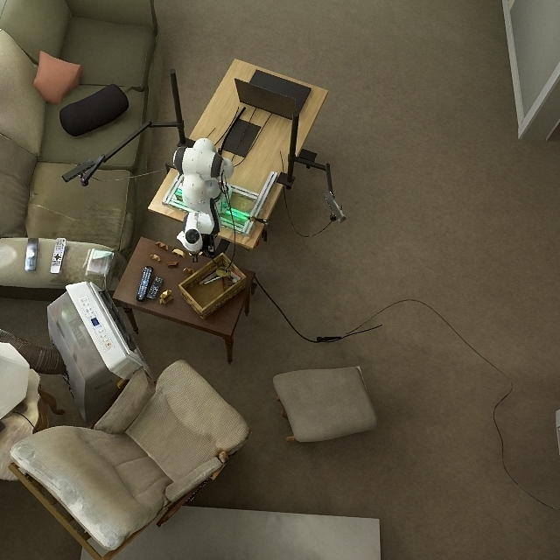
**Question:** Give the depth of the dark bolster pillow at [106, 99] relative to the camera. In feet, please. Tell me briefly.
**Answer:** That's 12.6 feet.

**Question:** Give the depth of the wooden box at [213, 291] relative to the camera. In feet, please. Tell me briefly.
**Answer:** That's 11.1 feet.

**Question:** Give the depth of the paper at [101, 260] relative to the camera. In feet, please. Tell me briefly.
**Answer:** That's 10.8 feet.

**Question:** Give the depth of the larger black remote at [140, 295] relative to the camera. In feet, please. Tell me briefly.
**Answer:** That's 10.9 feet.

